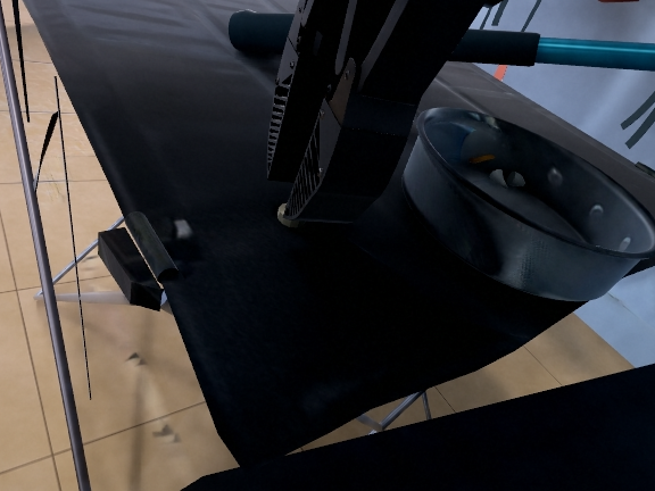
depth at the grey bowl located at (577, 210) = 0.33 meters
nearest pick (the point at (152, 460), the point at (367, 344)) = the point at (367, 344)
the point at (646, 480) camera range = 0.29 meters
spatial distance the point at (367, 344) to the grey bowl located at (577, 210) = 0.23 meters
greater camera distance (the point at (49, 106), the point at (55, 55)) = the point at (49, 106)
